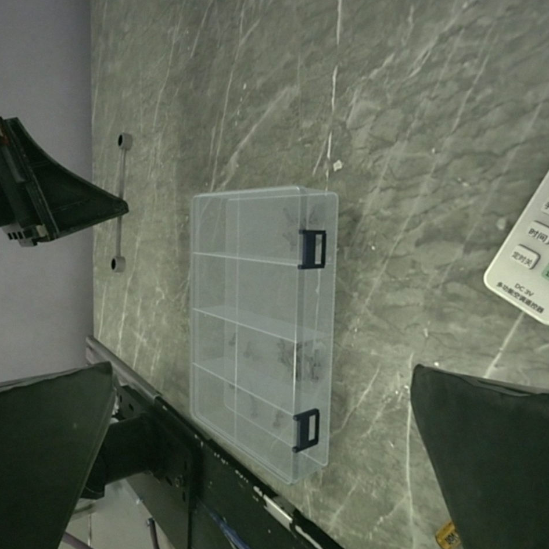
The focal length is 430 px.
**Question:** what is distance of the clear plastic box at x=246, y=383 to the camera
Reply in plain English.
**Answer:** From the viewpoint of this photo, the clear plastic box at x=246, y=383 is 31 centimeters away.

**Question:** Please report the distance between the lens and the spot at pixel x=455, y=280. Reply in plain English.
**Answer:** The z-distance from the camera to the spot at pixel x=455, y=280 is 22 centimeters.

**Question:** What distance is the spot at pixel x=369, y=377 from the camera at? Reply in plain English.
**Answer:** The range from the camera to the spot at pixel x=369, y=377 is 27 centimeters.

